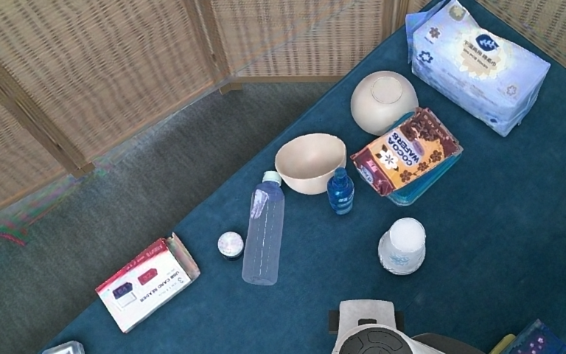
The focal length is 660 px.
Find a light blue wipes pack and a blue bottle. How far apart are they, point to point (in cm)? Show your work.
Light blue wipes pack: at (477, 67), depth ≈ 106.4 cm
Blue bottle: at (337, 203), depth ≈ 102.4 cm
Offset in the image plane ≈ 31.8 cm
Depth offset = 106.4 - 102.4 = 4.0 cm
Straight-line distance = sqrt(offset in the image plane^2 + depth offset^2) = sqrt(31.8^2 + 4.0^2) = 32.1 cm
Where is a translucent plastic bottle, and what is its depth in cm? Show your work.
Pixel: (270, 231)
Edge pixels: (258, 284), (269, 180)
Apparent span = sqrt((269 - 258)^2 + (284 - 180)^2) = 105 px
Physical span ≈ 16.6 cm
Distance from the camera = focal length * physical span / apparent span = 660 * 16.6 / 105 = 104.3 cm
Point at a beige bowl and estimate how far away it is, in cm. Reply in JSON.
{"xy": [312, 176], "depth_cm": 110.2}
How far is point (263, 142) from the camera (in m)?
1.969
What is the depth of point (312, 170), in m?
1.111
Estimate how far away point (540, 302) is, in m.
1.012
